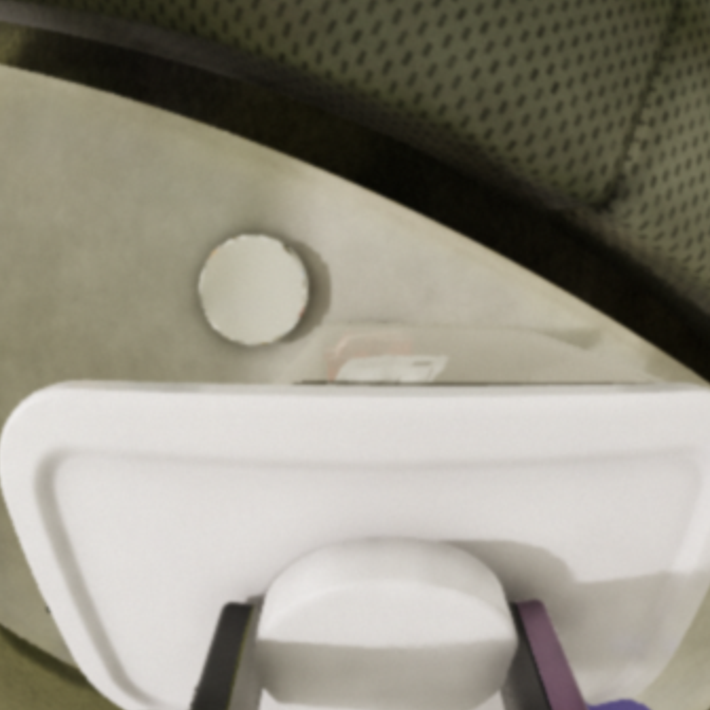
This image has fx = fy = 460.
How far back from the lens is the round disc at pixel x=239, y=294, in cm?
around 25.9 cm
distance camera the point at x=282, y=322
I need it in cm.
around 26.3 cm
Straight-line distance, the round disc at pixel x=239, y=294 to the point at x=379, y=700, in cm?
around 22.3 cm
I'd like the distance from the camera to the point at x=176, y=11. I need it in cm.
around 26.6 cm
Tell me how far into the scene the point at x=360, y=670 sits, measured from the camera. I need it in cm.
around 7.2 cm
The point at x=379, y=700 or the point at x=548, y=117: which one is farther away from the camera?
the point at x=548, y=117
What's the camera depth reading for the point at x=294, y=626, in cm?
around 6.9 cm
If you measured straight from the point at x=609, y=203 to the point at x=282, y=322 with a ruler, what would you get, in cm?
around 28.6 cm
